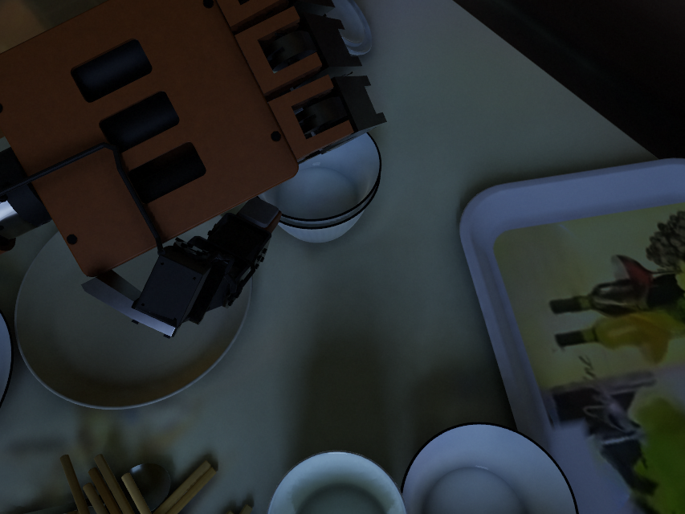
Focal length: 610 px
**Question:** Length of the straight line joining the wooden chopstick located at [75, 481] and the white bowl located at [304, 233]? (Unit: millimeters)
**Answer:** 253

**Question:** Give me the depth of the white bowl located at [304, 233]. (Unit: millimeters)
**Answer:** 511

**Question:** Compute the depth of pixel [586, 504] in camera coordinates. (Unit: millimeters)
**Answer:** 435

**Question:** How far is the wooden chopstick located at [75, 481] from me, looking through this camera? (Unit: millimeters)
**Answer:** 432

